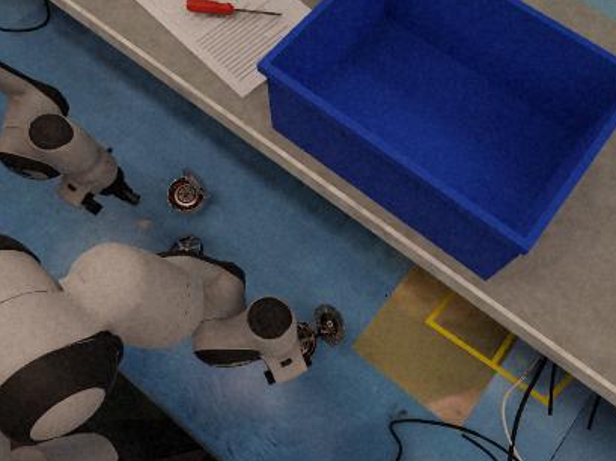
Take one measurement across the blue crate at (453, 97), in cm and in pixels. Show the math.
True size ≈ 41.9 cm
Edge pixels: (319, 3), (576, 184)
Size in the image = √((576 − 319)² + (184 − 3)²) = 314 px
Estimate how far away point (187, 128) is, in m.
1.326
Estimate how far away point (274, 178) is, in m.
1.282
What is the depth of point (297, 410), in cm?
110.0
